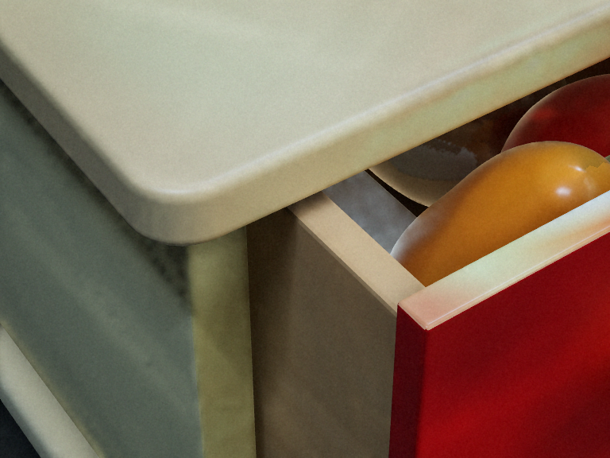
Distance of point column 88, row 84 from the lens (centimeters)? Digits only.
17.7
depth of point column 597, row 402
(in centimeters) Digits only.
19.6
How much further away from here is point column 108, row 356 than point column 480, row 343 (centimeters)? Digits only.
6.3
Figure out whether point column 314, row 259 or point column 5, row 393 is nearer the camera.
point column 314, row 259
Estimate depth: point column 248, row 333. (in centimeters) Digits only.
19.9
